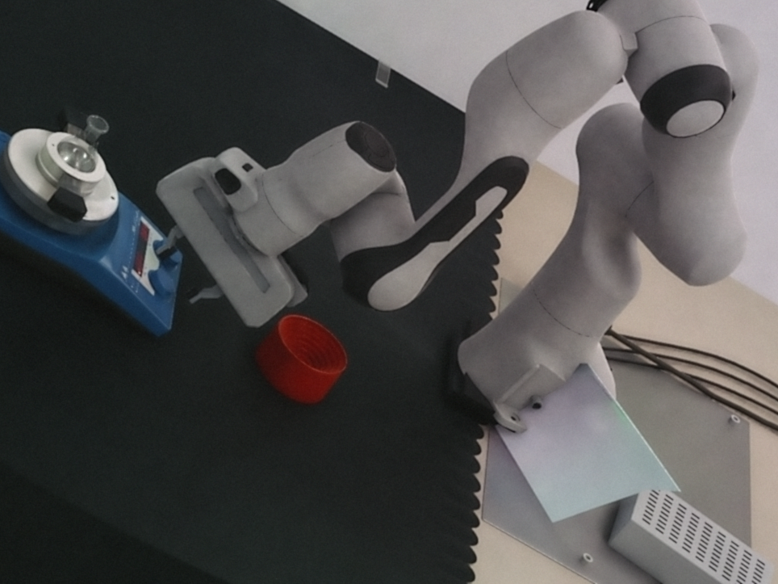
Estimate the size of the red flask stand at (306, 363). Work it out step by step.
Real size ≈ 9.5 cm
Edges: (269, 333), (333, 384)
Size in pixels = sqrt((333 - 269)^2 + (384 - 333)^2) = 82 px
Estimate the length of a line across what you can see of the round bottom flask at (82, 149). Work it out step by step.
Real size ≈ 6.5 cm
Edges: (67, 165), (108, 124)
Size in pixels = sqrt((108 - 67)^2 + (165 - 124)^2) = 58 px
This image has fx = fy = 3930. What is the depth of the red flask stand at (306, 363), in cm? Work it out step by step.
Depth = focal length * real size / size in pixels = 3930 * 9.5 / 82 = 455.3 cm
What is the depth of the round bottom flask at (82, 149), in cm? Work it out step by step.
Depth = focal length * real size / size in pixels = 3930 * 6.5 / 58 = 440.4 cm
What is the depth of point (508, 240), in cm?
516.1
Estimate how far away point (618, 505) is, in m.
4.834
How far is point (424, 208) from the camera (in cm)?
509.1
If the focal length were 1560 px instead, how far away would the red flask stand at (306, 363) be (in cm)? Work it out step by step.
Depth = focal length * real size / size in pixels = 1560 * 9.5 / 82 = 180.7 cm
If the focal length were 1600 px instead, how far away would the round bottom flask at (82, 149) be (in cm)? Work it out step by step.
Depth = focal length * real size / size in pixels = 1600 * 6.5 / 58 = 179.3 cm
